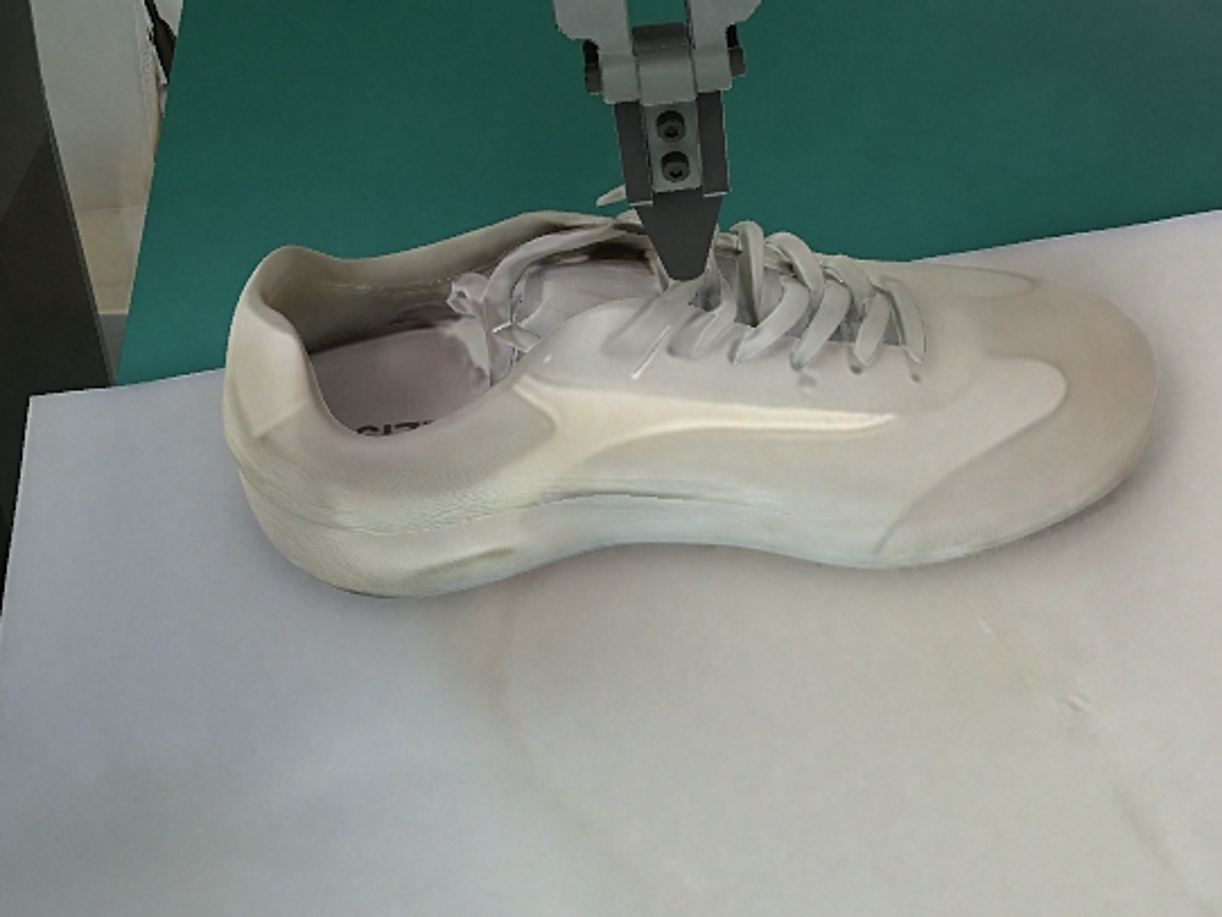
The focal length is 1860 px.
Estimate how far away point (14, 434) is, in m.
0.908
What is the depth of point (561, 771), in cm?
44.5
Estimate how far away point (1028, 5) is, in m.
0.663
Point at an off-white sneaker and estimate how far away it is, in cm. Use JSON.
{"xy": [570, 324], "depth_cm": 43.3}
